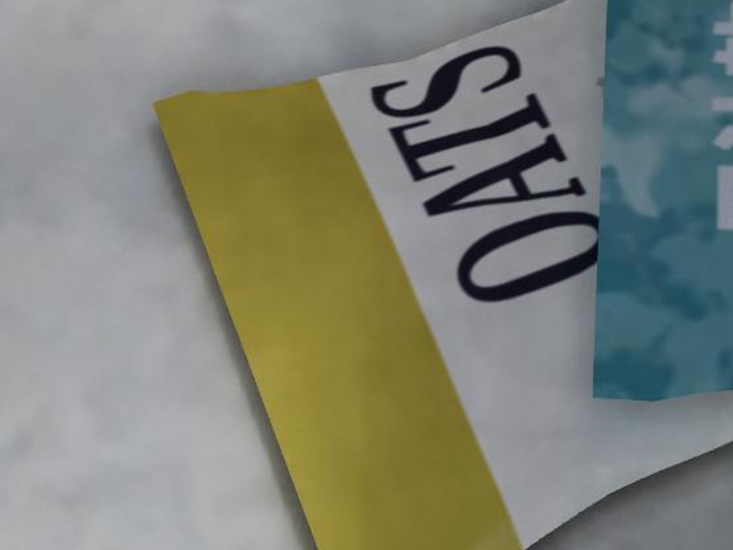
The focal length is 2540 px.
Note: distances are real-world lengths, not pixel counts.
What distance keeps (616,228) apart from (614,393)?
2.7 centimetres

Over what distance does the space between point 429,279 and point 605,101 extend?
0.128 feet

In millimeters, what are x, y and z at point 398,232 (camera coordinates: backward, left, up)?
(-378, -5, 6)

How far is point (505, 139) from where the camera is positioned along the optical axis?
387mm

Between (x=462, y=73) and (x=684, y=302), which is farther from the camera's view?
(x=462, y=73)

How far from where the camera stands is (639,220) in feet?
1.218

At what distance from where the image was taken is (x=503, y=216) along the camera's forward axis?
1.237 ft

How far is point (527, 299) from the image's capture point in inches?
14.56

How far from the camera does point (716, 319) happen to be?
36.3 cm

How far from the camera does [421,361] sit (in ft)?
1.210

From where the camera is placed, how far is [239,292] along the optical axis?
380mm

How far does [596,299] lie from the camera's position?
0.365 metres

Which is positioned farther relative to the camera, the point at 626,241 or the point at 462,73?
the point at 462,73

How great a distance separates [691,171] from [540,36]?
0.037 metres

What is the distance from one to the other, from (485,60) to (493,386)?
0.188 feet

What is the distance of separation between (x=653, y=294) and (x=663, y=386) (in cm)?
1.5

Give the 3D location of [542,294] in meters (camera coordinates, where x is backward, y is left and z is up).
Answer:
(-0.370, -0.026, -0.003)

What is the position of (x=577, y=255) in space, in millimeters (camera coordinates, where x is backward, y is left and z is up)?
(-374, -31, 3)

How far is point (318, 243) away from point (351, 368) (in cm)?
2.2

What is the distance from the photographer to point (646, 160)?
376 mm

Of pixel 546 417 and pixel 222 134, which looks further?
pixel 222 134
